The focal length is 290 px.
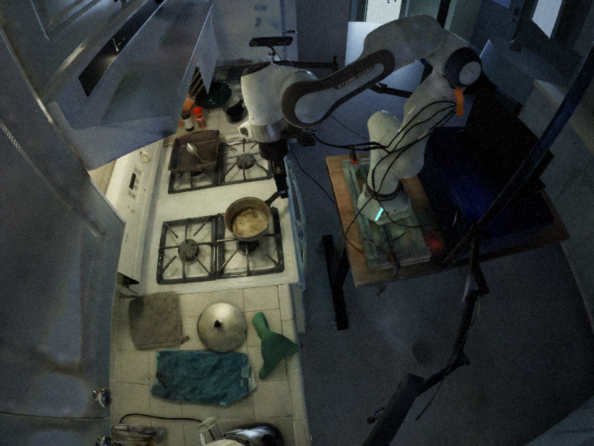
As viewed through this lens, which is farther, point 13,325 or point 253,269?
point 253,269

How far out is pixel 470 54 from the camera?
1.665 feet

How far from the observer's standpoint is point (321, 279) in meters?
1.91

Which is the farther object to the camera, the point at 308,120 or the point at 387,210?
the point at 387,210

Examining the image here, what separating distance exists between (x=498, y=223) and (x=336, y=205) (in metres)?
0.66

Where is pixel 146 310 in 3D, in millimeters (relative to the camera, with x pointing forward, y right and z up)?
(876, -507, -293)

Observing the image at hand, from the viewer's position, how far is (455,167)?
1.02m

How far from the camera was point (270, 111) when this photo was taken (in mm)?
612

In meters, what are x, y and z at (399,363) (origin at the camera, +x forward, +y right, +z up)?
(1.593, 0.629, -0.861)

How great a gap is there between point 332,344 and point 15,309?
1686mm

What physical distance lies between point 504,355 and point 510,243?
3.730 ft

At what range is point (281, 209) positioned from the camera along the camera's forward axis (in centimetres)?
109.9

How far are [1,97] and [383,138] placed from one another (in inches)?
34.32

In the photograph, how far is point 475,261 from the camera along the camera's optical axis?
29.35 inches

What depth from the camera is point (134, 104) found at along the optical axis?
40.4 centimetres

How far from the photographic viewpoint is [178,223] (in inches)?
42.51

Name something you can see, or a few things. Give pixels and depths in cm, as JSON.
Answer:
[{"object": "grey quilted pot holder", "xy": [154, 324], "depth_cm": 85.2}, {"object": "dark baking pan", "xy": [205, 152], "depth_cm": 124.1}, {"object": "blue towel", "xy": [182, 376], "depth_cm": 76.3}, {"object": "silver lid", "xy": [214, 320], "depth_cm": 84.6}, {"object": "grate", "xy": [210, 275], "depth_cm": 94.7}]

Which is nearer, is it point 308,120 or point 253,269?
point 308,120
